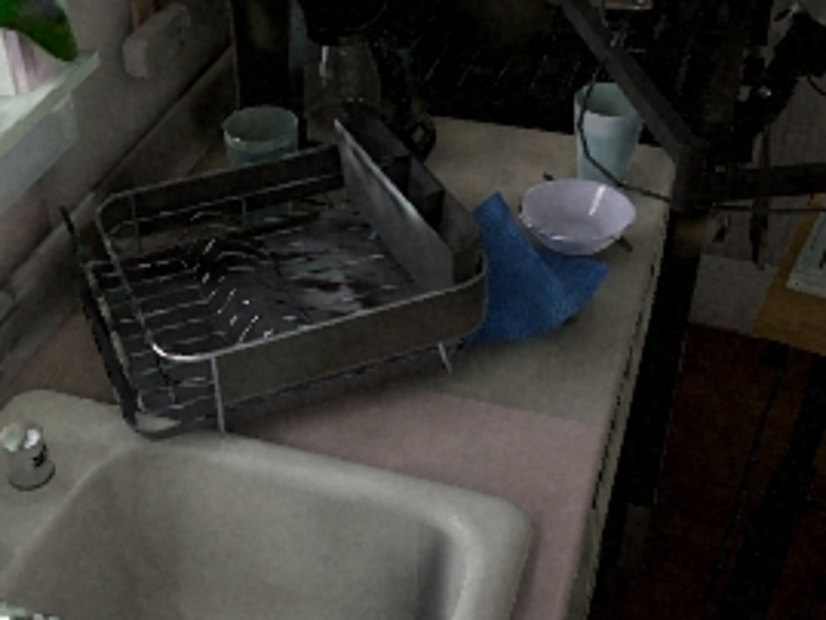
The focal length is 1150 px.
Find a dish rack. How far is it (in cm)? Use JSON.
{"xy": [345, 329], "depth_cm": 111.1}
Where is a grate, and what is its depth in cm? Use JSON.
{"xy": [732, 56], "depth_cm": 168.9}
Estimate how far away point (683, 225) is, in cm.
165.0
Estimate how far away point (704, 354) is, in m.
2.632
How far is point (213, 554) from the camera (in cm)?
118.7
